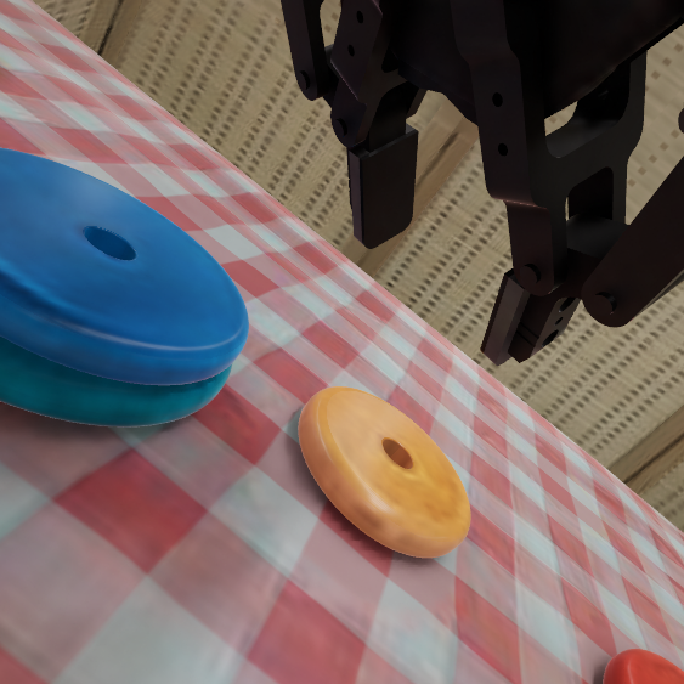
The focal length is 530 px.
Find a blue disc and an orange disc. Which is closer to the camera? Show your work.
Blue disc: at (136, 277), depth: about 16.7 cm
Orange disc: at (356, 453), depth: about 20.2 cm
Compare the depths: 16.7 < 20.2
Closer: blue disc
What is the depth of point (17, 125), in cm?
27.2
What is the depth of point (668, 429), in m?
0.726
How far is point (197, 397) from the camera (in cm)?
17.2
